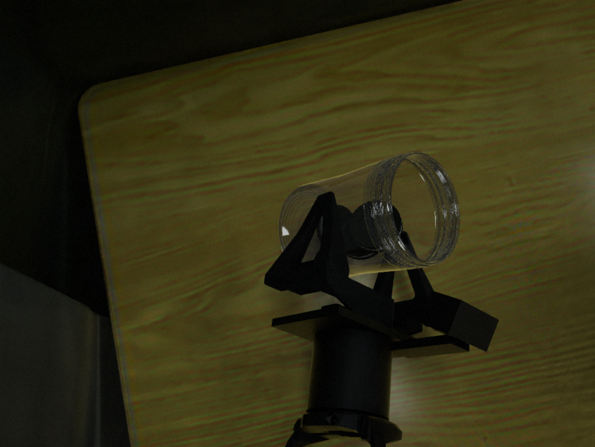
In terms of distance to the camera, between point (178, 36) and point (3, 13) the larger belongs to point (178, 36).
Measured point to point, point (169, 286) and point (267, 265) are 4 inches apart.
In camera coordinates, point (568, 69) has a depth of 25 inches.
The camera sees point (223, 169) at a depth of 25 inches.
